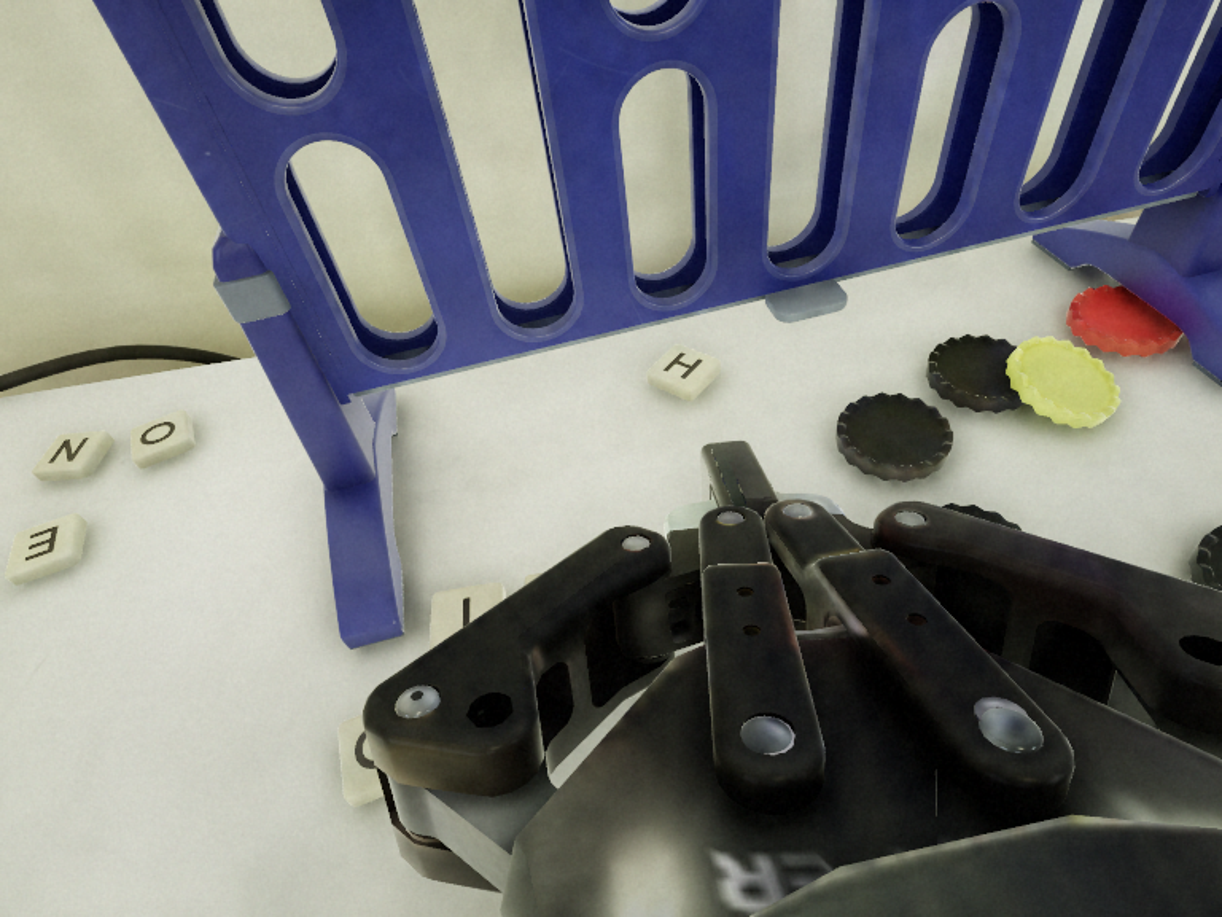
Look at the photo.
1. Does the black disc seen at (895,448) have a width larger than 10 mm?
yes
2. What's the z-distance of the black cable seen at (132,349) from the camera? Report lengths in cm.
28.9 cm
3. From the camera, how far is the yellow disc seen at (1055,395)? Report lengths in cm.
20.5 cm
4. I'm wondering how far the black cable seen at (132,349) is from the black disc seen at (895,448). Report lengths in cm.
29.5 cm
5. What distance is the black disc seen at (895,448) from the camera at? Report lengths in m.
0.204 m
